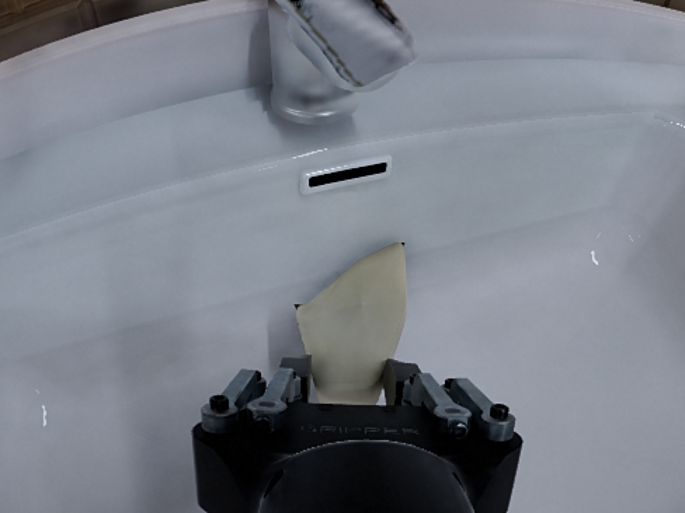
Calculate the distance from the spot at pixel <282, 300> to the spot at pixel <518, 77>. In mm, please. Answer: 221 millimeters
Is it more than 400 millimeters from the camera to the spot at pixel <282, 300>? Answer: no
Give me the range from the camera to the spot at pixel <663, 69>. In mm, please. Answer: 338 millimeters
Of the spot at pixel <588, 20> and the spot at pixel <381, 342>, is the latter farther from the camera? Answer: no
